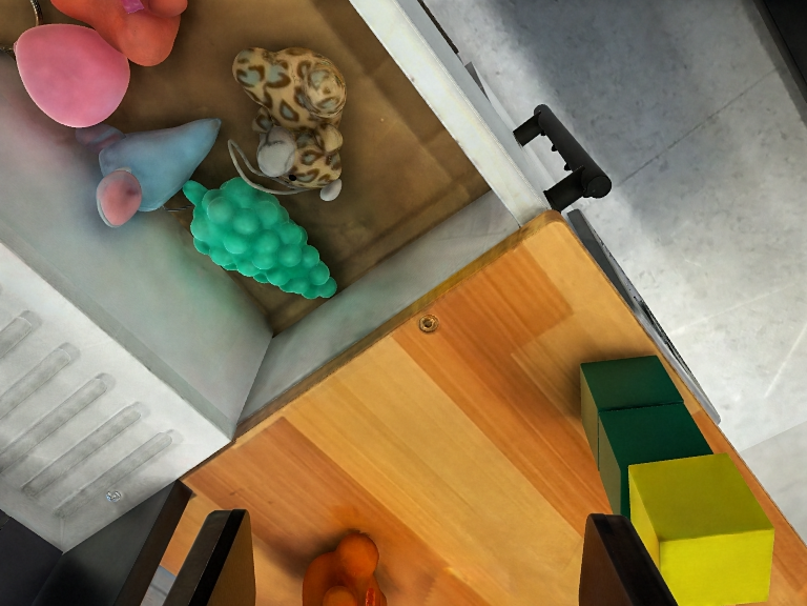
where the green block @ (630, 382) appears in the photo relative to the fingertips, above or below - above
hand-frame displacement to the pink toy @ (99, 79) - left by 12.6 centimetres, up by 9.2 centimetres, forward by 16.8 centimetres
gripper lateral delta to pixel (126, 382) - left by 11.5 centimetres
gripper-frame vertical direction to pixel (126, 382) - down
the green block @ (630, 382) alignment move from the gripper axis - right by 8.0 centimetres, down by 1.5 centimetres
